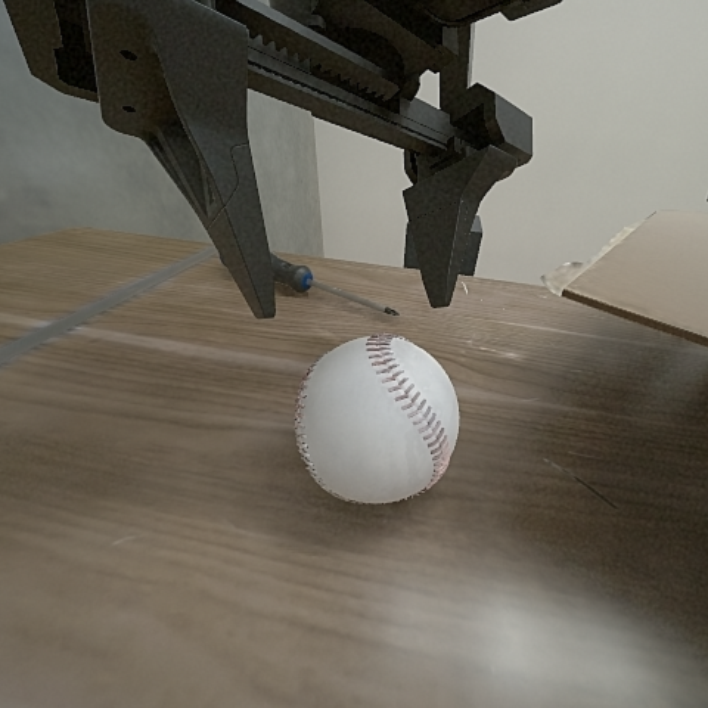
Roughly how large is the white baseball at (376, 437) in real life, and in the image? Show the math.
Real span ≈ 6.7 cm
Endpoints: (376, 333), (376, 504)
Apparent span = 504 - 333 = 171 px
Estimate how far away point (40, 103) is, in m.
0.390
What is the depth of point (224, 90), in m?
0.082
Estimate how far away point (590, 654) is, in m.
0.112
